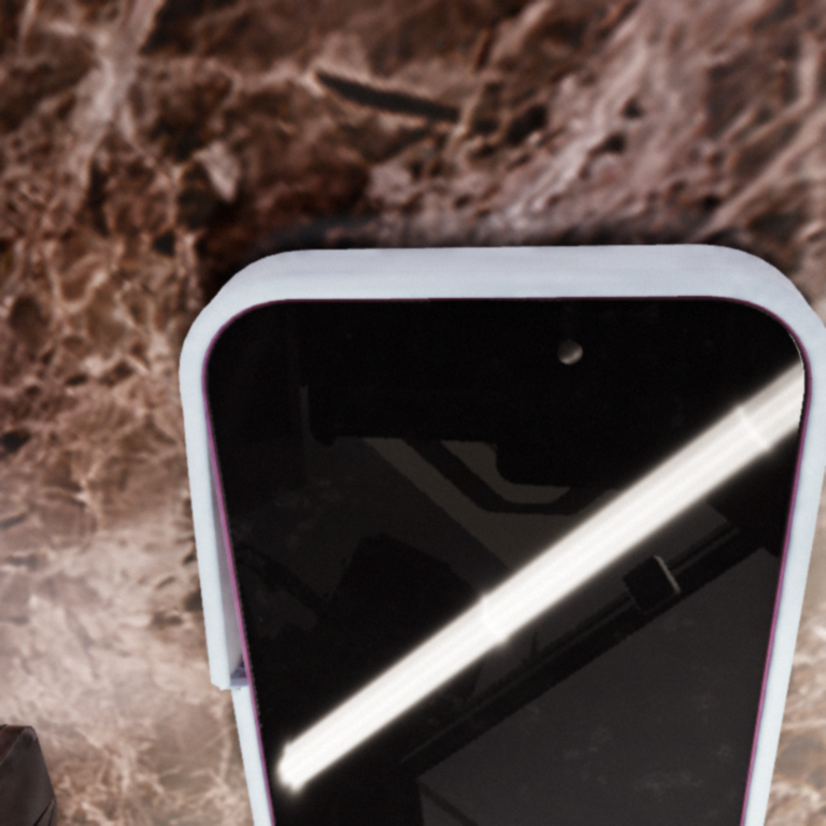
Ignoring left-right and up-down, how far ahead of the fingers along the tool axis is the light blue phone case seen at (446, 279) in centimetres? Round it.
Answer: 3
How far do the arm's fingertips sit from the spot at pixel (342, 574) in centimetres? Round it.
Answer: 3
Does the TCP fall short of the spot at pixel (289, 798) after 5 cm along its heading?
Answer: No
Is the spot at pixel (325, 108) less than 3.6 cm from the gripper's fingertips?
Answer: No
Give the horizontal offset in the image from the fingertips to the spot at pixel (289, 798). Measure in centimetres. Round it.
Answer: left: 3
